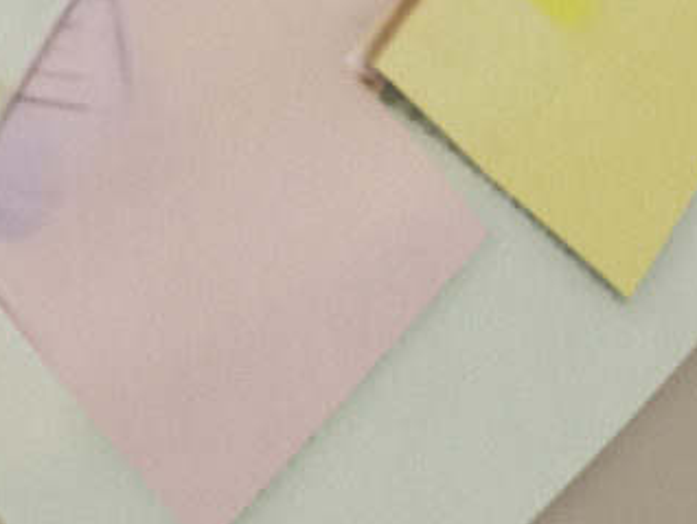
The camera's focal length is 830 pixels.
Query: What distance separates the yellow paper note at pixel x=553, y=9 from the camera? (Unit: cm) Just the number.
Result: 20.1
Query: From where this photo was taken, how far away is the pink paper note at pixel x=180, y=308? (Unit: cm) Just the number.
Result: 16.8
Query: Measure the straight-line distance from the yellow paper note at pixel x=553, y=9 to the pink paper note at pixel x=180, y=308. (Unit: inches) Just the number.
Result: 4.7
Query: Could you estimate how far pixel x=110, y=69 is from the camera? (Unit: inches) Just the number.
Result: 7.1
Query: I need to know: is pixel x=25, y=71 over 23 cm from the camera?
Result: No
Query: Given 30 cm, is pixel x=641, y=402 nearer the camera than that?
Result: Yes
